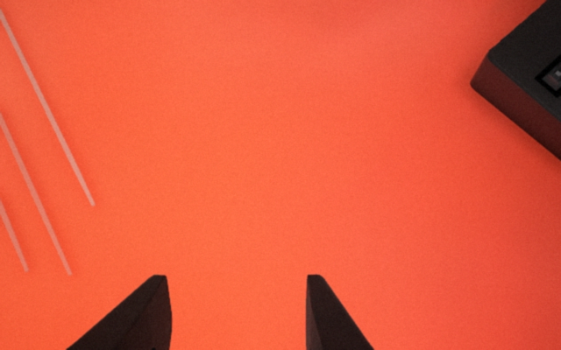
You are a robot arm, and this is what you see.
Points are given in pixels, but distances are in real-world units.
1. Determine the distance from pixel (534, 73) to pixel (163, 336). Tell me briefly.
approx 19.2 centimetres
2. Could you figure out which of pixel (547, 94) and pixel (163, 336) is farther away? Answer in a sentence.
It would be pixel (547, 94).
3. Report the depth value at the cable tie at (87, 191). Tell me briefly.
24.0 centimetres or so.
